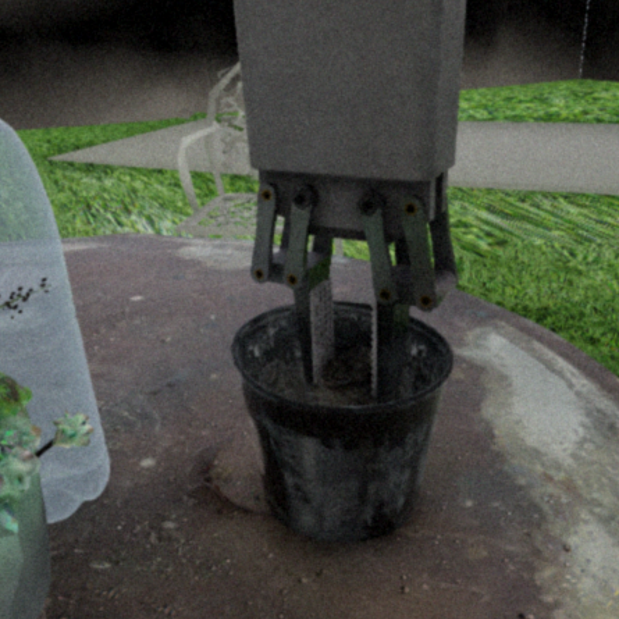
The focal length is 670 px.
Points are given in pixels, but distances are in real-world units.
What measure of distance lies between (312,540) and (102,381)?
240mm

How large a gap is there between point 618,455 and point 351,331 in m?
0.186

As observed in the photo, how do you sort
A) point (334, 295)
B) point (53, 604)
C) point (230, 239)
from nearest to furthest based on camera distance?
point (53, 604), point (334, 295), point (230, 239)

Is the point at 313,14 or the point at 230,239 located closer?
the point at 313,14

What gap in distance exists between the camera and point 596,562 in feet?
1.110

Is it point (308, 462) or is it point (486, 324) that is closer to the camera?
point (308, 462)

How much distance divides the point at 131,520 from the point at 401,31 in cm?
27.8

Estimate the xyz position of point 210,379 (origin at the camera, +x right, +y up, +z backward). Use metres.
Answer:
(-0.075, -0.053, -0.509)

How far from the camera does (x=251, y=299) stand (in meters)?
0.676

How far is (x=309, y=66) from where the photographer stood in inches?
11.45

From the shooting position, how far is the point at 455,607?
308mm

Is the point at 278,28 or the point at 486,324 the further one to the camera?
the point at 486,324

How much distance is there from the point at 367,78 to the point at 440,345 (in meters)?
0.147

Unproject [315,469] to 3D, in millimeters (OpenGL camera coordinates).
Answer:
(3, -75, -318)

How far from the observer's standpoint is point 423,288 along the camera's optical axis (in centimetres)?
30.9

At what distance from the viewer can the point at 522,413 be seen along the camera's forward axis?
1.550 feet

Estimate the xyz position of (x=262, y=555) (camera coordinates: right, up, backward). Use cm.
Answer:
(-2.4, -12.3, -33.7)

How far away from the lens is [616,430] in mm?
450

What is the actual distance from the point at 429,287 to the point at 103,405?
0.907ft

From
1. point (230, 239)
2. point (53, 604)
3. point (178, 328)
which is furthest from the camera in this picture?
point (230, 239)

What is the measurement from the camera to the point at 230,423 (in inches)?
17.75

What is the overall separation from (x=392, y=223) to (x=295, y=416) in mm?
98

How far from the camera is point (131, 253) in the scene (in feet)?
2.767
